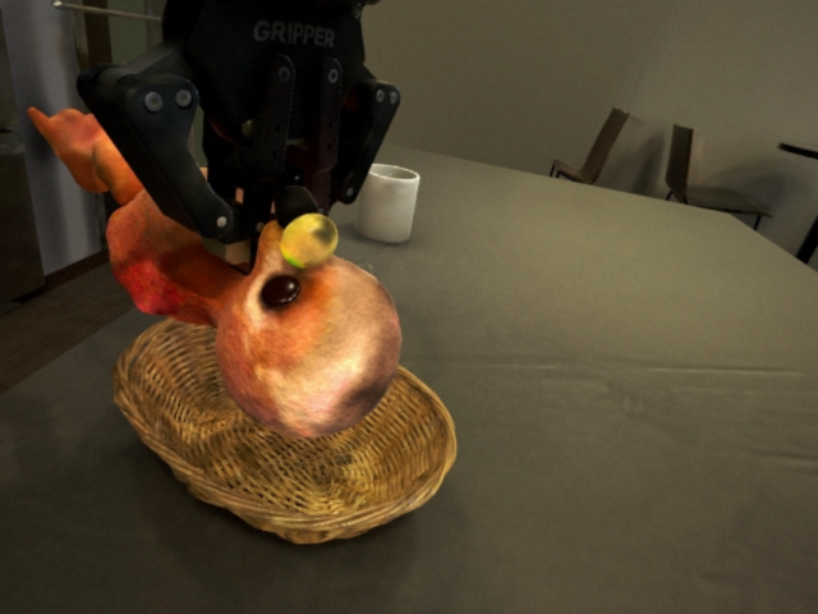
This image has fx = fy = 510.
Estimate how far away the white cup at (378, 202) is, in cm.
73.3
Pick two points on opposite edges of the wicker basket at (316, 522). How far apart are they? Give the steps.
True size: about 17.7 cm
Opposite edges: (117, 406), (445, 474)
Apparent size = sqrt((445 - 117)^2 + (474 - 406)^2) = 335 px
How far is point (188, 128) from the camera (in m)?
0.158
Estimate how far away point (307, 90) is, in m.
0.194
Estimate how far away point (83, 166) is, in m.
0.280
